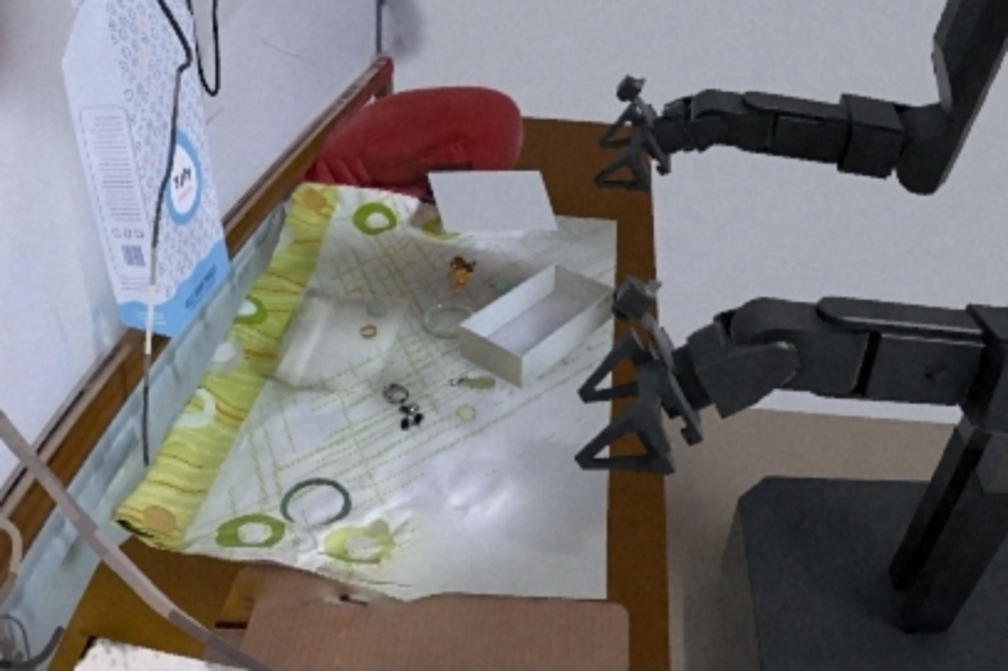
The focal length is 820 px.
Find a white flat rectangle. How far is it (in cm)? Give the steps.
Location: (459, 209)
Opposite edges: (435, 202), (549, 199)
Size in pixels = √((549 − 435)² + (202 − 199)²) = 114 px
Real size ≈ 17.2 cm
Depth = focal length × real size ÷ size in pixels = 820 × 17.2 ÷ 114 = 123.7 cm
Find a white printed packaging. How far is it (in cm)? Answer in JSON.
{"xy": [132, 157], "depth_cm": 67.1}
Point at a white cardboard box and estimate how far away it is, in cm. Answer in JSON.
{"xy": [546, 323], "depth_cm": 105.1}
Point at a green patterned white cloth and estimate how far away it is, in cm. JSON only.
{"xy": [283, 385], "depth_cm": 91.3}
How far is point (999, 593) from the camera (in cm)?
135.5
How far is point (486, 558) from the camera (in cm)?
72.1
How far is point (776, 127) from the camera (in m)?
1.08
